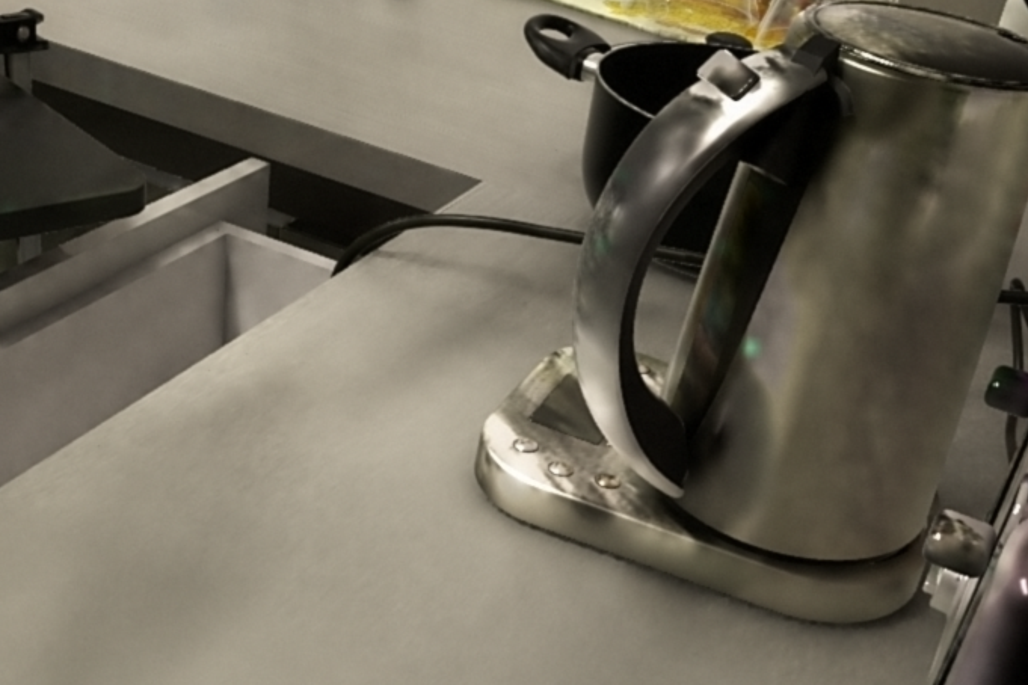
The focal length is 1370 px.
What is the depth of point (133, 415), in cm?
70.5
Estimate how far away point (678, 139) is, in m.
0.539
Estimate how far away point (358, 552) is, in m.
0.637
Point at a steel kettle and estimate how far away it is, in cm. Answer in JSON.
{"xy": [932, 125], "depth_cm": 53.9}
